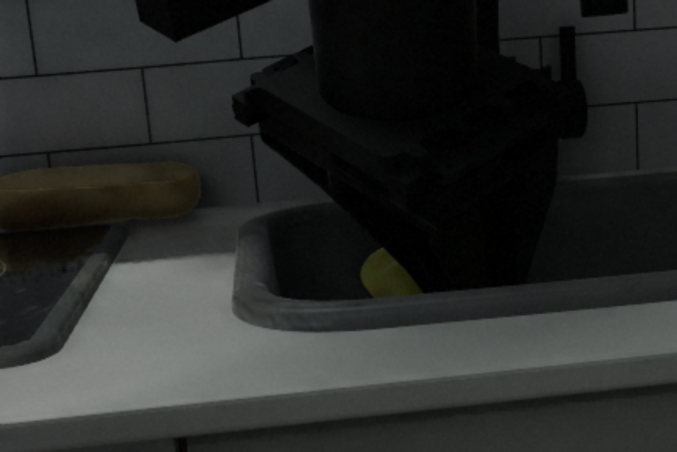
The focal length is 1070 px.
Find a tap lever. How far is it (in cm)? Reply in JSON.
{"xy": [575, 104], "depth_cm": 50.8}
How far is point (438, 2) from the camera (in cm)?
33.7
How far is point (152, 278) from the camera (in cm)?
39.9
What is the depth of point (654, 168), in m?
0.562
